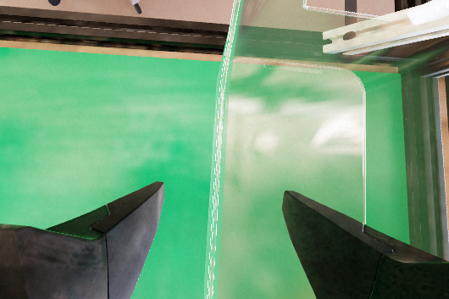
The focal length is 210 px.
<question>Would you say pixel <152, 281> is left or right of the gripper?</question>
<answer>left</answer>
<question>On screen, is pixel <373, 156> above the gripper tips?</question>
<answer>yes</answer>
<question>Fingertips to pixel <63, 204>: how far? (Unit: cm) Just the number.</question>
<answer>14.7</answer>
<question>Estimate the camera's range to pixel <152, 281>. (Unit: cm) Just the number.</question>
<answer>17.9</answer>
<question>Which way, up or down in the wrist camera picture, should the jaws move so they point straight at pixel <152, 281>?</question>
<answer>down</answer>
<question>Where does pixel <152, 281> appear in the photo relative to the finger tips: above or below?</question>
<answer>below</answer>
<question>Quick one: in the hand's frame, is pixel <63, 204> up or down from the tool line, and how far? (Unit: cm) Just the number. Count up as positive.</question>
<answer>-4.2</answer>
